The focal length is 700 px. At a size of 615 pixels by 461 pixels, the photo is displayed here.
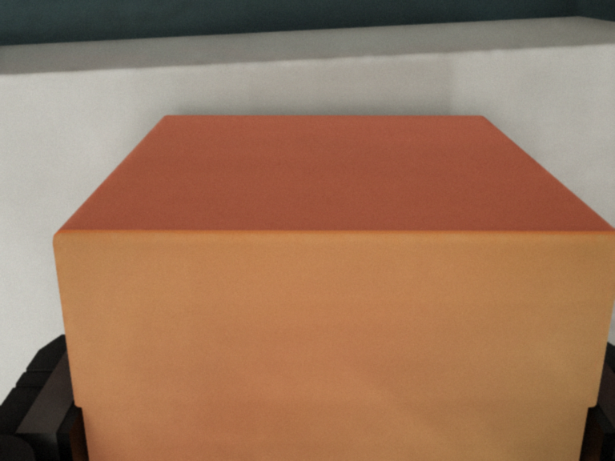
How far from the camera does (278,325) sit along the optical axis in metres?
0.086

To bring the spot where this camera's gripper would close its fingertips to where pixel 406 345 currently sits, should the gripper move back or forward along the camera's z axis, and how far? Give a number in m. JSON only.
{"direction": "back", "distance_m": 0.036}

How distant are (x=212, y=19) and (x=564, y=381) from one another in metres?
0.177

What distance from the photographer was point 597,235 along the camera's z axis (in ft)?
0.269

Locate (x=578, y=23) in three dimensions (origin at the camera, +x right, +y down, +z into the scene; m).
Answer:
(0.079, -0.060, 0.203)

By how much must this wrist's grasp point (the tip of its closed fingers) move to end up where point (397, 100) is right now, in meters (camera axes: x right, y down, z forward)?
(0.017, -0.051, 0.034)

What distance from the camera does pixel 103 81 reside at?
0.154 m

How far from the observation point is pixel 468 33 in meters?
0.192

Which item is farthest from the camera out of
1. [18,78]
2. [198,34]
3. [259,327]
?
[198,34]

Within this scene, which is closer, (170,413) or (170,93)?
(170,413)

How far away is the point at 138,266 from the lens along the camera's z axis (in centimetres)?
8.3

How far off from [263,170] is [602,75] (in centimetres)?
9.2

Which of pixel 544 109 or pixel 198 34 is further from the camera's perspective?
pixel 198 34

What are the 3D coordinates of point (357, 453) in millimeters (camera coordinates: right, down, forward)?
(7, 30, 93)

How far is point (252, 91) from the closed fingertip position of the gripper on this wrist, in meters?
0.064

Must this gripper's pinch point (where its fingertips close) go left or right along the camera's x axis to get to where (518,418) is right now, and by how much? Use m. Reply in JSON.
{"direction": "right", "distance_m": 0.024}

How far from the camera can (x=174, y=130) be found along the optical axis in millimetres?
131

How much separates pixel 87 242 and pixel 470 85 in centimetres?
10.3

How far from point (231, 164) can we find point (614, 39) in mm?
103

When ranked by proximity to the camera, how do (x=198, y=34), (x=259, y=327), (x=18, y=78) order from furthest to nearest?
1. (x=198, y=34)
2. (x=18, y=78)
3. (x=259, y=327)

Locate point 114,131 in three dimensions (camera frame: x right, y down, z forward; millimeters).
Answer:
(-44, -22, 158)

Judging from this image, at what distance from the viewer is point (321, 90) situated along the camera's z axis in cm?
15.6

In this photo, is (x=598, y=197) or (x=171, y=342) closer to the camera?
(x=171, y=342)

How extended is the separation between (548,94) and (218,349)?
106 mm

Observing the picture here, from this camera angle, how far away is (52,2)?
0.225 meters

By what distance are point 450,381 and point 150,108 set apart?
9.8 centimetres

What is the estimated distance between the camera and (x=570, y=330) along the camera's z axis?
8.6 centimetres
